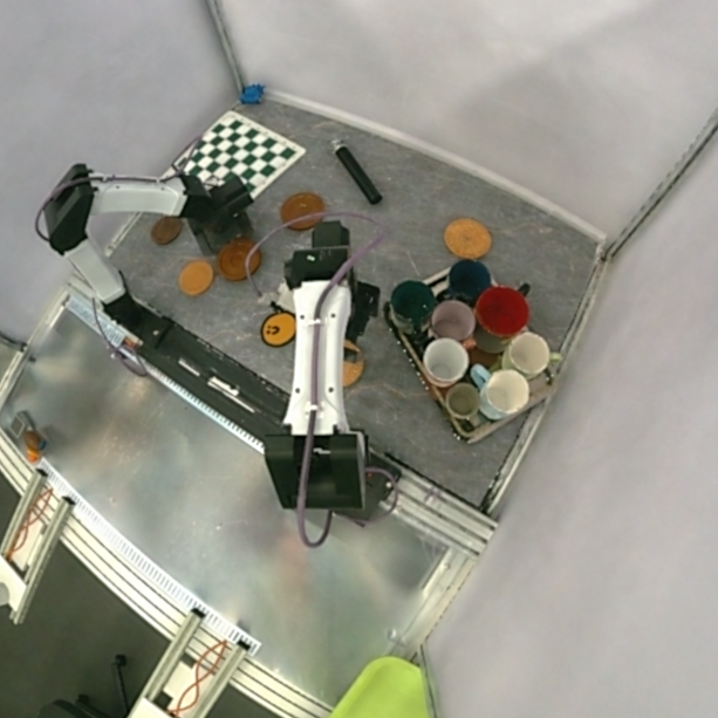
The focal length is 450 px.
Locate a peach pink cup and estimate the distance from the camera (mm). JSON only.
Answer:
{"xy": [439, 364], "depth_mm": 912}

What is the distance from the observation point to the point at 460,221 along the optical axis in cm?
100.8

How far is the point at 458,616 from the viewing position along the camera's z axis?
68.9 centimetres

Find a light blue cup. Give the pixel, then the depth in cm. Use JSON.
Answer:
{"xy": [501, 396], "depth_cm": 88.2}

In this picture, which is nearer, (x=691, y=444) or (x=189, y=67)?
(x=691, y=444)

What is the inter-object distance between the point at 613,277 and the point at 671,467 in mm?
765

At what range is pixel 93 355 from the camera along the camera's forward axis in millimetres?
982

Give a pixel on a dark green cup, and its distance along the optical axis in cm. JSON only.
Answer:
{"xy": [409, 306], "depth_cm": 95.2}

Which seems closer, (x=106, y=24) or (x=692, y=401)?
(x=692, y=401)

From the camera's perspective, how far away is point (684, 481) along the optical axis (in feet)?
1.01

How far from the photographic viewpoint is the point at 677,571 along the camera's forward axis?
250 mm

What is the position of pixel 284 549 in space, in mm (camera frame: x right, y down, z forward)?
(-151, 377, 829)

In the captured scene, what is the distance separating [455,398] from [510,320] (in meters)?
0.21

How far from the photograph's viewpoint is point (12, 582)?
78.9cm

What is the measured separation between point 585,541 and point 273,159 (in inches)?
43.72

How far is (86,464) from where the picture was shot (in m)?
0.91

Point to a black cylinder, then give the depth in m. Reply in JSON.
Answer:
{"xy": [360, 172], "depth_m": 1.029}

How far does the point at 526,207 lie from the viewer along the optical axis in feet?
3.35

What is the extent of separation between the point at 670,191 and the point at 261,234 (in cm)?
91.9

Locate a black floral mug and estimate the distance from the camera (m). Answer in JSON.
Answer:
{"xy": [504, 306], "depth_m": 0.908}

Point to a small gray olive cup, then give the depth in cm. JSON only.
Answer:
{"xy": [465, 401], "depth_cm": 88.4}

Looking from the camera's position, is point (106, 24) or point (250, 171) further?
point (250, 171)

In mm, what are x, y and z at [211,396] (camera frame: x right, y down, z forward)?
(-317, 78, 930)
